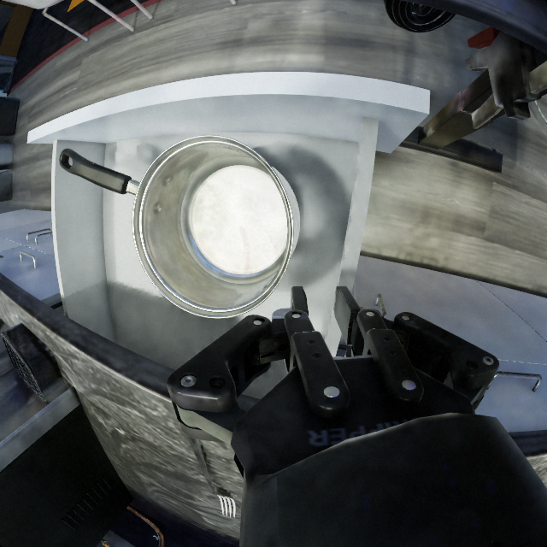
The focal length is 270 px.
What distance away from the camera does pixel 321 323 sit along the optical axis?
335mm

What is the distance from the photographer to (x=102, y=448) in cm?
32.1

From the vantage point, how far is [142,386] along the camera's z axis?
0.212 metres

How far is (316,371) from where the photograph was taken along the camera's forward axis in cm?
8.0

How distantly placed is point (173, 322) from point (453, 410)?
40.9cm

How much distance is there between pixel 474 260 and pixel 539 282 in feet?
1.326

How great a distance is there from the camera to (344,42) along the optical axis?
73.3 centimetres

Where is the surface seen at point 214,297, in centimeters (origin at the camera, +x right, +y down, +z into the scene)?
(-6.5, 2.7, 29.0)

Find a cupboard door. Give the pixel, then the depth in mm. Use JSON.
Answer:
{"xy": [525, 304], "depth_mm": 577}

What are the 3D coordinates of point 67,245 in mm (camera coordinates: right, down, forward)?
(-324, -44, 330)

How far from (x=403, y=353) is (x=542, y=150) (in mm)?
1301

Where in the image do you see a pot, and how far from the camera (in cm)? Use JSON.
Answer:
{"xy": [199, 219], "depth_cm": 33.1}

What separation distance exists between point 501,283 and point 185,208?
1.179m

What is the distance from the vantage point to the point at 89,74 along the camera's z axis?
41.45 inches

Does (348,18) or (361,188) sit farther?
(348,18)

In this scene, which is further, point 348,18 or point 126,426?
point 348,18

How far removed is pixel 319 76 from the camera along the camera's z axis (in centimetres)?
13.8

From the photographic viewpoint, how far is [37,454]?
189 mm

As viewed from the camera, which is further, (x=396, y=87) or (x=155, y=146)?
(x=155, y=146)
